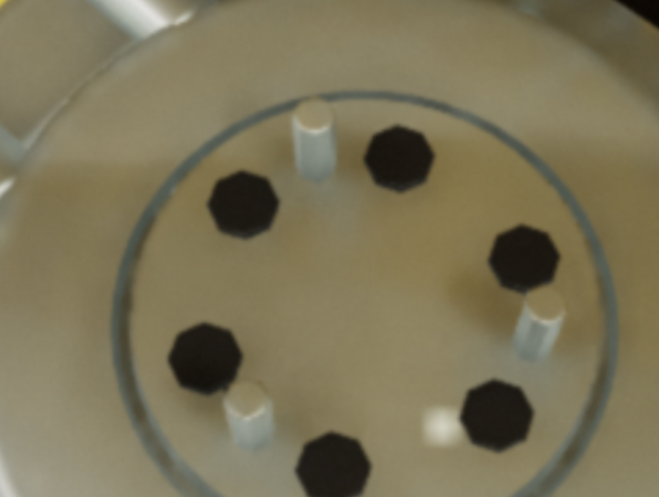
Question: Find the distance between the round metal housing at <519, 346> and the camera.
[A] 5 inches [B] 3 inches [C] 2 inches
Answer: [A] 5 inches

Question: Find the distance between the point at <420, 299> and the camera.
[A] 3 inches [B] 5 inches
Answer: [B] 5 inches

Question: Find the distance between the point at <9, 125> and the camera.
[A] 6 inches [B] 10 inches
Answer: [A] 6 inches

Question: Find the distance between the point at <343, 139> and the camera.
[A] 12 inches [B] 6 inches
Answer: [B] 6 inches

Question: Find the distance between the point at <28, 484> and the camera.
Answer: 5 inches.

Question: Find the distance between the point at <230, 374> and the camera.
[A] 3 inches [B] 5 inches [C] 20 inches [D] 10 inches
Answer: [B] 5 inches

